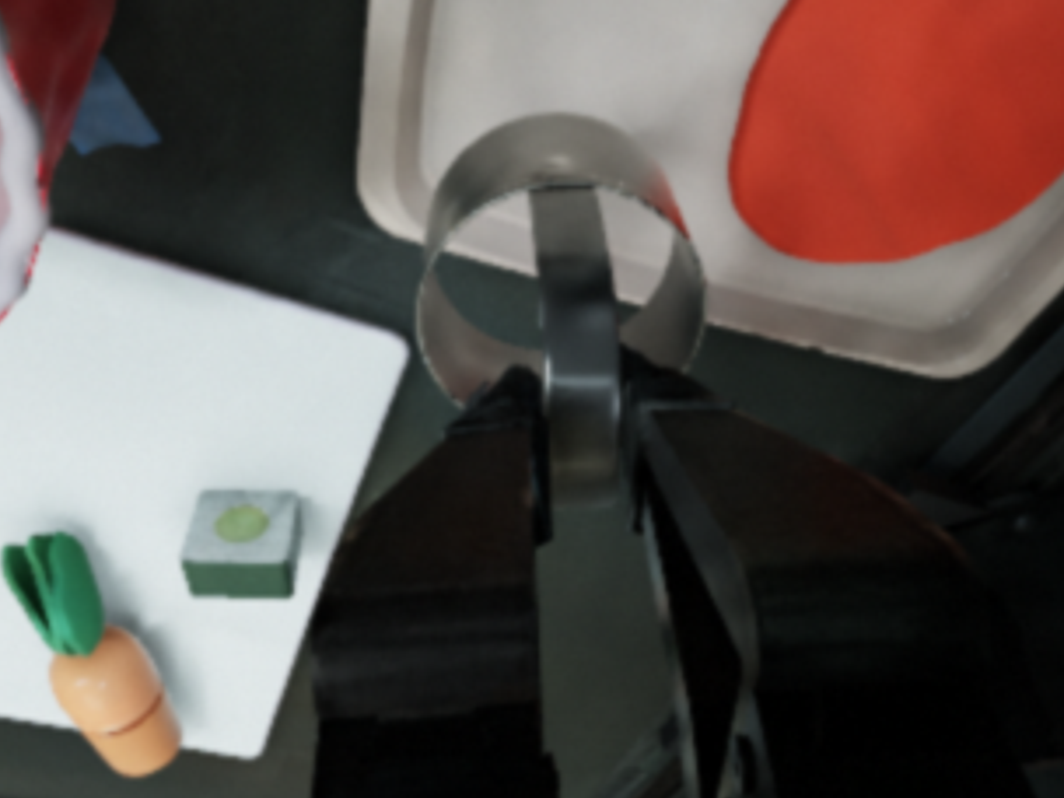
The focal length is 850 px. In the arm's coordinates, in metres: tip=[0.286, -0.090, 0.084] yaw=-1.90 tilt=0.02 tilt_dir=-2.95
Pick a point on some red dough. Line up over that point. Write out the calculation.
Red dough: pixel (925, 71)
Where the gripper would land: (528, 117)
Error right in the picture: about 0.103 m
Error up in the picture: about 0.007 m
Picture right, in the arm's axes = (cos(yaw), sin(yaw)) = (cos(-1.90), sin(-1.90)) = (-0.323, -0.946)
Picture up, in the arm's axes = (-sin(yaw), cos(yaw)) = (0.946, -0.323)
Move = error right * picture right + error up * picture up = 0.103 * (-0.323, -0.946) + 0.007 * (0.946, -0.323) = (-0.027, -0.100) m
Target = tip + move = (0.286, -0.090) + (-0.027, -0.100) = (0.259, -0.190) m
Length of the move = sqrt((-0.027)^2 + (-0.100)^2) = 0.104 m
Lined up to begin with (within 0.02 m)? 0.104 >= 0.02, so no
